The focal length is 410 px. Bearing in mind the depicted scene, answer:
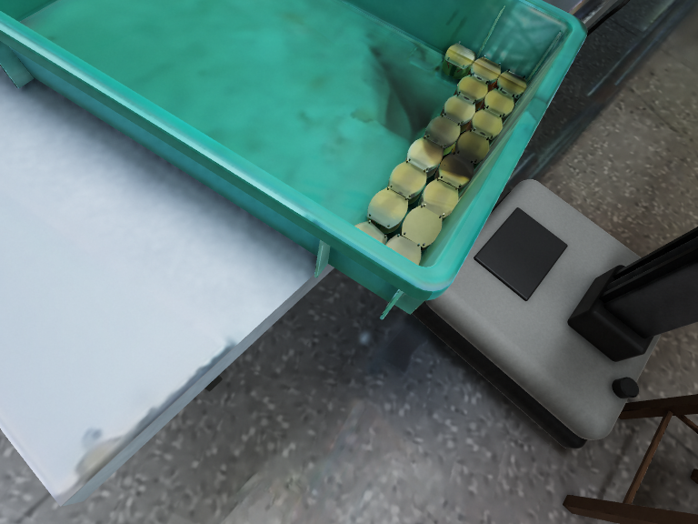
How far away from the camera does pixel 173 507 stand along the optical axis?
828 millimetres

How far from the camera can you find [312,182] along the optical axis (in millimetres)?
324

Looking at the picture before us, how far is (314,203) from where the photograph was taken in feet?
0.754

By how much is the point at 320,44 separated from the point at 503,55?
17.2 cm

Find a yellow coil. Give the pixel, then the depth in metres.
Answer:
[433,152], 0.330 metres

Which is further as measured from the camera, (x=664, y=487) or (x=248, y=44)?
(x=664, y=487)

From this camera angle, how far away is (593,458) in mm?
975

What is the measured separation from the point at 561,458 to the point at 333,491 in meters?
0.543

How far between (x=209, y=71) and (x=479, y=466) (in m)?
0.954

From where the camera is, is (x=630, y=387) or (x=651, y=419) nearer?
(x=630, y=387)

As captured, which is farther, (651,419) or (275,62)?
(651,419)

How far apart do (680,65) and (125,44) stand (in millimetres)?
2119

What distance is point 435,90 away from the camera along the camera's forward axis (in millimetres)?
385

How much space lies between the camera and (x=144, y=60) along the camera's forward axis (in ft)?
1.163

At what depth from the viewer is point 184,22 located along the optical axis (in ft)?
1.247

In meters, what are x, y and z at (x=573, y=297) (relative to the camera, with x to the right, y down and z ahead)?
(0.511, 0.079, 0.931)

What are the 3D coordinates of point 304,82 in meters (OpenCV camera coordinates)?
(-0.040, -0.161, 0.368)

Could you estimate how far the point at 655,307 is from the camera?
745 millimetres
